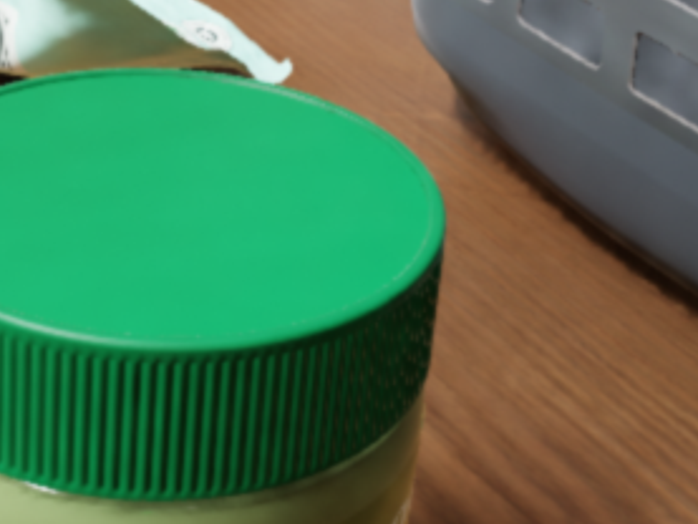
(1) Is it more than 30 inches from the camera to the light teal packet at (102, 13)? Answer yes or no.
Solution: no
(2) Okay, the spot at pixel (6, 386) versus the spot at pixel (406, 109): which one's closer to the camera?
Solution: the spot at pixel (6, 386)
(3) Which is the closer of the two, the spot at pixel (598, 258) or the spot at pixel (187, 497)?
Solution: the spot at pixel (187, 497)
(4) Estimate how far the light teal packet at (102, 13) lies from the spot at pixel (308, 424) in the physical scene.
Solution: ~7.4 inches
(5) Depth check: is the spot at pixel (215, 69) in front of the spot at pixel (326, 452) from the camera's point of view? Answer yes or no.
Solution: no
(6) Camera-to-spot at pixel (308, 424) range?
Solution: ~6.8 inches
(7) distance from the spot at pixel (215, 69) to the spot at pixel (6, 386)?
Solution: ~9.9 inches
